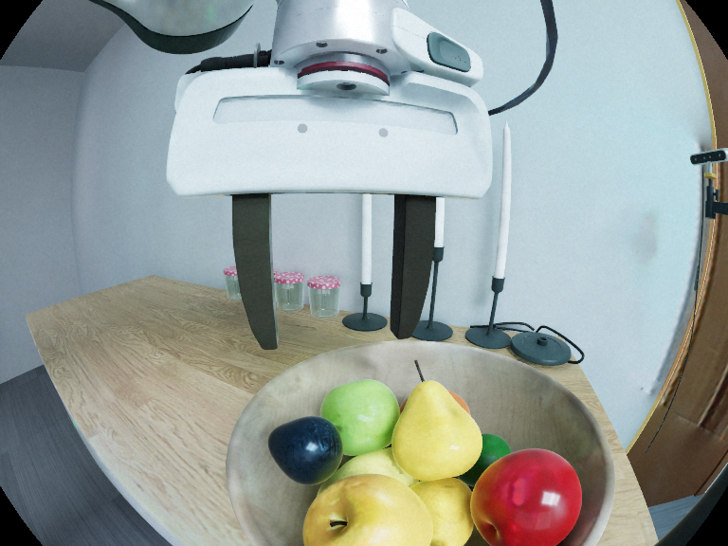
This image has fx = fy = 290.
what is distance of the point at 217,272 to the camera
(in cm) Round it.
approximately 93 cm
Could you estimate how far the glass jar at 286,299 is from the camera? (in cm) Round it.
approximately 74 cm
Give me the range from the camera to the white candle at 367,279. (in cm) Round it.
approximately 67 cm
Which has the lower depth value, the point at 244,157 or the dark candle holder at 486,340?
the point at 244,157
